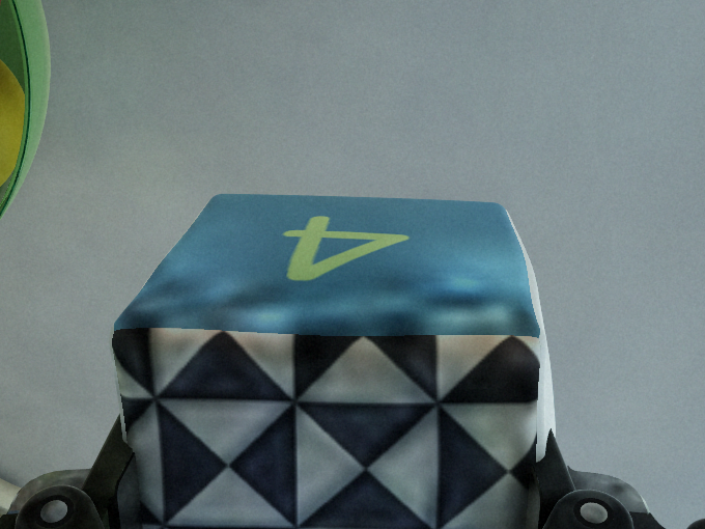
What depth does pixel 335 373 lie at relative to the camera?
0.135m

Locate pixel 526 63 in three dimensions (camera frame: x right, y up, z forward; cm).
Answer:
(6.5, 7.6, 29.1)

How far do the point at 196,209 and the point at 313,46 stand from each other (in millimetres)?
80

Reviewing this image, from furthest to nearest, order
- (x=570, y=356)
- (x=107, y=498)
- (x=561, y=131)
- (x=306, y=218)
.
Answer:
1. (x=570, y=356)
2. (x=561, y=131)
3. (x=306, y=218)
4. (x=107, y=498)

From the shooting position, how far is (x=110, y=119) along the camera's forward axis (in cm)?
29.7

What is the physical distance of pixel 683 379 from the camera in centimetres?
34.5

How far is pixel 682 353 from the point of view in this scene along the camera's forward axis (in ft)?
1.116

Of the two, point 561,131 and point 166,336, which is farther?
point 561,131

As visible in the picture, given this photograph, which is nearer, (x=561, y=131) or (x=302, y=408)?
(x=302, y=408)

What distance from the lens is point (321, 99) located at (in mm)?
295

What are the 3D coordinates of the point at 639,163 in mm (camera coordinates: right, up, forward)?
(113, 40, 306)

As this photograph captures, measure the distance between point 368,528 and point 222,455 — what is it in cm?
3.0

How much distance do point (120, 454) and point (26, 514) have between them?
0.070 ft

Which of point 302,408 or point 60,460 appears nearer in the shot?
point 302,408

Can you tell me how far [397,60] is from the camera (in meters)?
0.290

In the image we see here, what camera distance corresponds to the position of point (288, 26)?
0.285 metres

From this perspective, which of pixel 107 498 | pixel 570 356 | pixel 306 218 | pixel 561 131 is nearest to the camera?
pixel 107 498

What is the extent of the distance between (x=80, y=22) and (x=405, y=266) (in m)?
0.191

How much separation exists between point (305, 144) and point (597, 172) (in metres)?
0.116

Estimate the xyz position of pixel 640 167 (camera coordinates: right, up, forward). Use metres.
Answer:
(0.114, 0.038, 0.307)

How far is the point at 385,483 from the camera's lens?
14.2 cm

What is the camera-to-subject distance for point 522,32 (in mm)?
286

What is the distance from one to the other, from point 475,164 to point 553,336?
0.085 m
